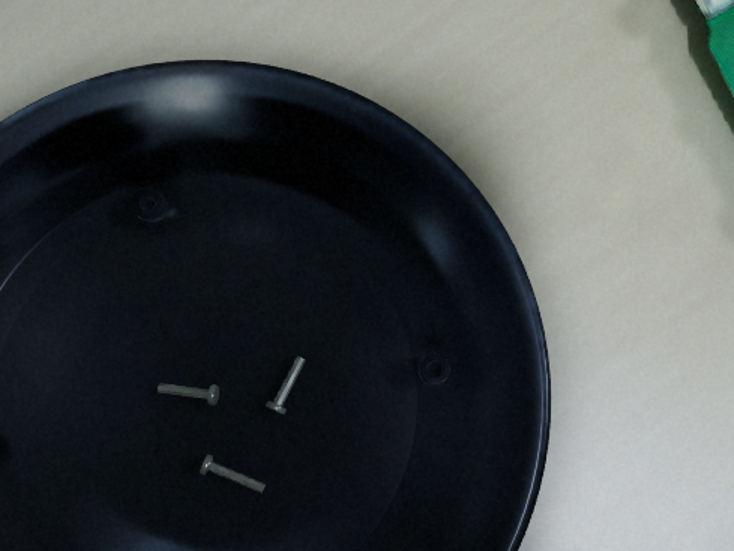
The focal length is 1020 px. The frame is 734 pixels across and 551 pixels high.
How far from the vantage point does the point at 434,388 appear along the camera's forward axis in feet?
0.746

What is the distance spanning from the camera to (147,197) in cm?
23.1

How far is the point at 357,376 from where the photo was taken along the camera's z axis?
229 mm

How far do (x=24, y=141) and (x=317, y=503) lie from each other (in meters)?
0.100

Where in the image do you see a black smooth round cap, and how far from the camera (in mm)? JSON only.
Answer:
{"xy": [333, 245], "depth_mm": 233}

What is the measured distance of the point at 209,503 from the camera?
0.227m

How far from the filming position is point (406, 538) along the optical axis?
0.731 ft

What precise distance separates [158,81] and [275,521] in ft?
0.324

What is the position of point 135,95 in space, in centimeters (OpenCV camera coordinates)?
(-4.9, -3.8, 22.8)

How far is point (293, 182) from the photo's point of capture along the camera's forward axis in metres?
0.234

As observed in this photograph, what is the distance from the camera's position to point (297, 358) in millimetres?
227

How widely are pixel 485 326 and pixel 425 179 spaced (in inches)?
1.36

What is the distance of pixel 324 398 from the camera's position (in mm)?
229

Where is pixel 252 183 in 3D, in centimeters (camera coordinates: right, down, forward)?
(-2.5, -2.0, 23.5)

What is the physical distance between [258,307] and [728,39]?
0.397 feet
